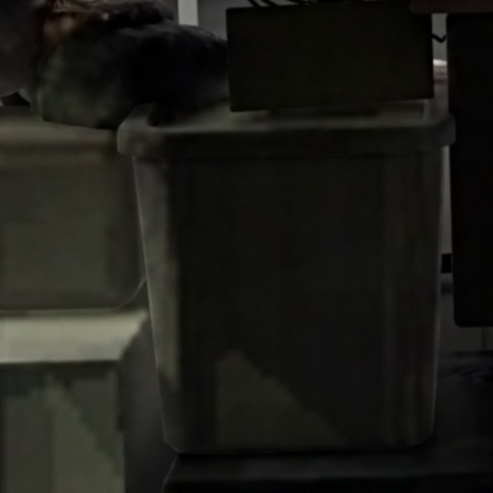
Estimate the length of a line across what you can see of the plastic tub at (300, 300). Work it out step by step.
Real size ≈ 26.5 cm
Edge pixels: (148, 294), (441, 250)
Size in pixels = √((441 − 148)² + (294 − 250)²) = 296 px
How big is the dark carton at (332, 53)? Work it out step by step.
Real size ≈ 19.4 cm
Edge pixels: (227, 60), (433, 48)
Size in pixels = √((433 − 227)² + (60 − 48)²) = 206 px
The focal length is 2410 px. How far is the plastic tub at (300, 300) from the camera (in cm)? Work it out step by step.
Distance from the camera = focal length × real size ÷ size in pixels = 2410 × 26.5 ÷ 296 = 215.8 cm
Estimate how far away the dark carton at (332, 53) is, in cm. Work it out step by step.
Distance from the camera = focal length × real size ÷ size in pixels = 2410 × 19.4 ÷ 206 = 227.0 cm
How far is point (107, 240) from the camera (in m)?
2.266
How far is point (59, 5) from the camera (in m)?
2.332
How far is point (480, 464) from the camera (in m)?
2.140
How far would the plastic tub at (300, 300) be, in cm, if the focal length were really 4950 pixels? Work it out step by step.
Distance from the camera = focal length × real size ÷ size in pixels = 4950 × 26.5 ÷ 296 = 443.2 cm
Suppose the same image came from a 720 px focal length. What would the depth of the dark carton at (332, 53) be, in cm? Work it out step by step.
Distance from the camera = focal length × real size ÷ size in pixels = 720 × 19.4 ÷ 206 = 67.8 cm
